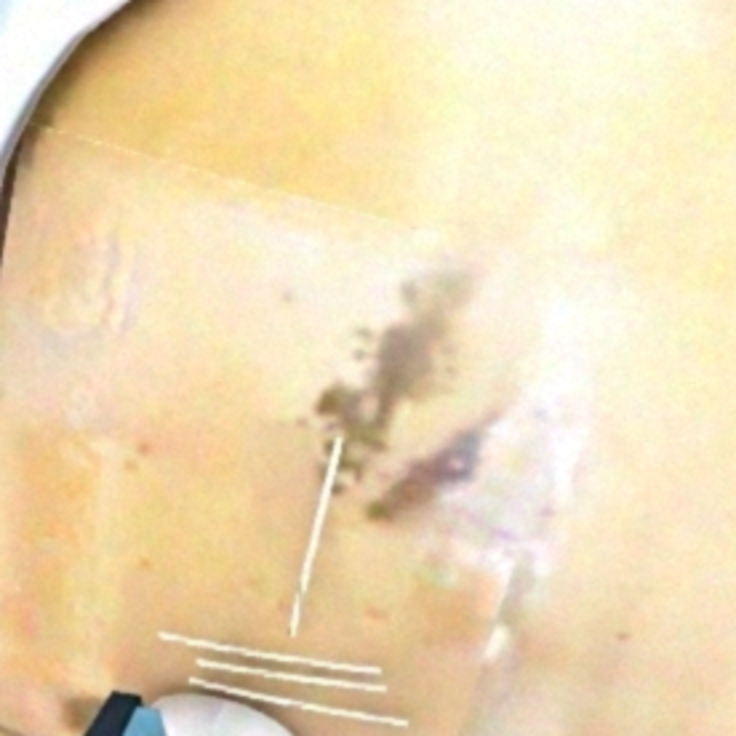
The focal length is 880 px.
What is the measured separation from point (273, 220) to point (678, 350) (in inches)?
4.05

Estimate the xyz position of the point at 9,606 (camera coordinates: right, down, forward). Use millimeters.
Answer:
(-112, 78, 257)

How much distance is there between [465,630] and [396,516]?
0.04 meters

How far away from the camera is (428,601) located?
9.11 inches

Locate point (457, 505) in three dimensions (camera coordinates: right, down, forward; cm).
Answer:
(2.2, 3.5, 22.2)

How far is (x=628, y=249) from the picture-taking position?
20.0 cm

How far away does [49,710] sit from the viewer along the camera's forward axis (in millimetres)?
267

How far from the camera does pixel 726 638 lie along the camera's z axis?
224 mm

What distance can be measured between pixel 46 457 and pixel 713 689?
0.20 metres

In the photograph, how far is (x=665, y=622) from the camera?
0.740 feet

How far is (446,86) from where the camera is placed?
0.644 feet

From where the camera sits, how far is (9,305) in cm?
22.9

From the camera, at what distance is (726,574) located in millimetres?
219

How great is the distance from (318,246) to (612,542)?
0.347 feet

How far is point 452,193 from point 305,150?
3.7 centimetres

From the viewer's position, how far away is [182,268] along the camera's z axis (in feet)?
0.71

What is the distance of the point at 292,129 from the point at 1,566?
160mm

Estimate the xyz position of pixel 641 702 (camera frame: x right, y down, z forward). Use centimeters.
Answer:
(7.4, 9.9, 23.4)
